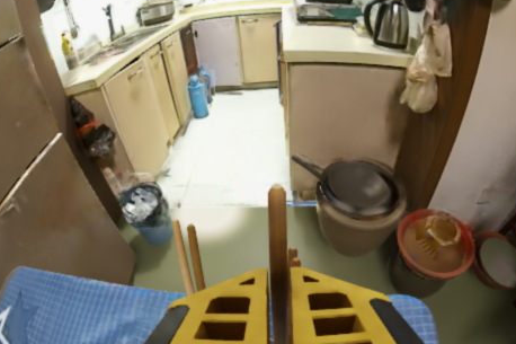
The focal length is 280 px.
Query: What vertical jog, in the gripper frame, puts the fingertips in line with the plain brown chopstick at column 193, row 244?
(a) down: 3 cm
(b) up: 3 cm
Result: a
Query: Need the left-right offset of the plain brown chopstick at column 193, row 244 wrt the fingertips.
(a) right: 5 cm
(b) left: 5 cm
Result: b
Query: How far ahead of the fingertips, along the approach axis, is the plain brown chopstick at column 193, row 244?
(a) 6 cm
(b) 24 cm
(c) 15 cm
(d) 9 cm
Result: a
